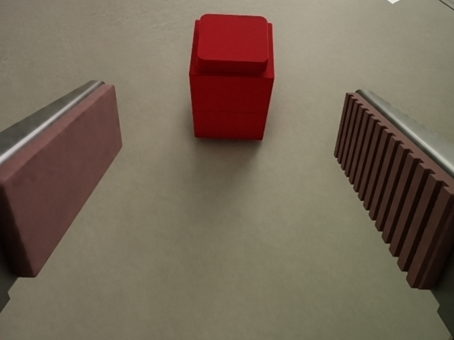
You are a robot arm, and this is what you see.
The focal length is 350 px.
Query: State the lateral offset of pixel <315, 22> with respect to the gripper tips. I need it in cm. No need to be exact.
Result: right: 5cm
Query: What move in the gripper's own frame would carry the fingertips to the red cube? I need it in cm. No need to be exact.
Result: left: 0cm; up: 1cm; forward: 3cm
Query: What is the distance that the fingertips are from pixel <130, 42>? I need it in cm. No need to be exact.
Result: approximately 12cm
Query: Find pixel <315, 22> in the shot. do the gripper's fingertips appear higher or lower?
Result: lower
